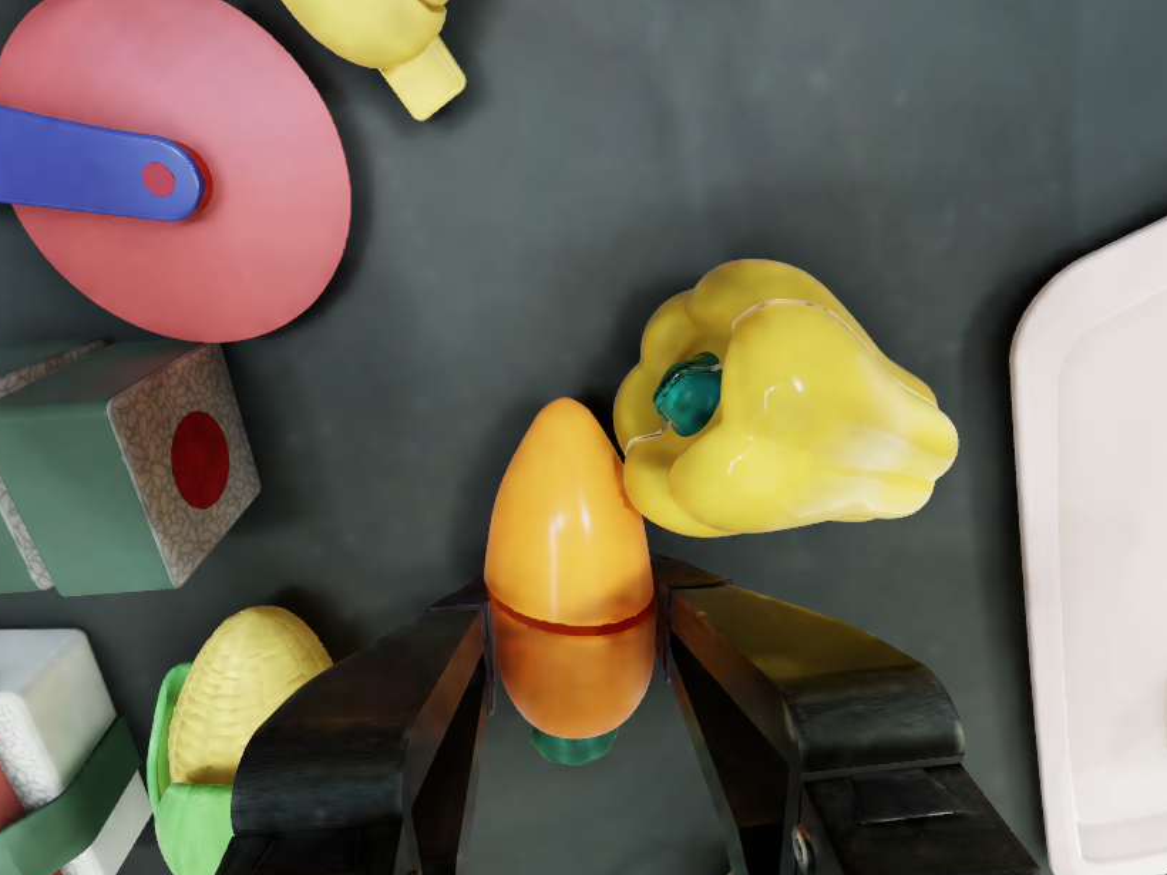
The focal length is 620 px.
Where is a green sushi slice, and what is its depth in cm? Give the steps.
Pixel: (150, 427)
Opposite edges: (84, 357), (189, 576)
Size in pixels = sqrt((189 - 84)**2 + (576 - 357)**2) = 243 px
Real size ~ 4.5 cm
Depth = focal length * real size / size in pixels = 620 * 4.5 / 243 = 11.5 cm
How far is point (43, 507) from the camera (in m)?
0.101
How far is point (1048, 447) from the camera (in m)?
0.134
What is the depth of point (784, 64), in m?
0.113
